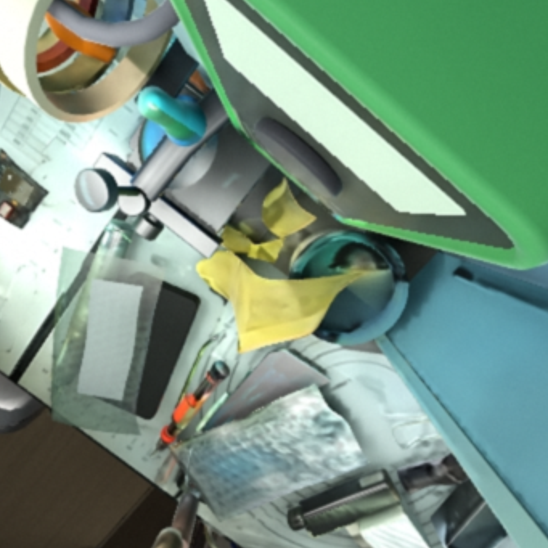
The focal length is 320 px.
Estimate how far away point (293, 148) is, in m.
0.09
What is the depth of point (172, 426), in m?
0.32
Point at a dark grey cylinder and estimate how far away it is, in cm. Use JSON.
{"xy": [333, 513], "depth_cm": 30.7}
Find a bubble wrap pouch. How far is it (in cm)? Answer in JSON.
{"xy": [293, 455], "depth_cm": 29.2}
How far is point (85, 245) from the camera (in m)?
0.31
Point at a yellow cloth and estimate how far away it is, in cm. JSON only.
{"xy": [264, 301], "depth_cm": 22.9}
